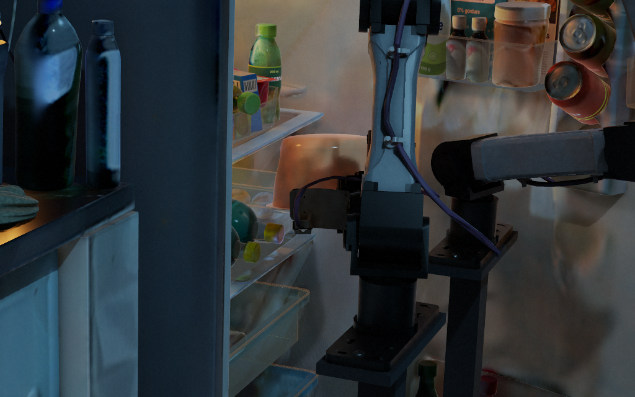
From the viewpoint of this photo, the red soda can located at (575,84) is 1.87 m away.
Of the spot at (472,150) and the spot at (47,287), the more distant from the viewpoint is the spot at (472,150).
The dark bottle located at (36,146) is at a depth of 1.53 m.
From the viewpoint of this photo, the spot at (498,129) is 2.08 m away.
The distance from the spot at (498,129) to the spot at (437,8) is 0.59 m.
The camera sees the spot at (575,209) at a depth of 2.03 m.
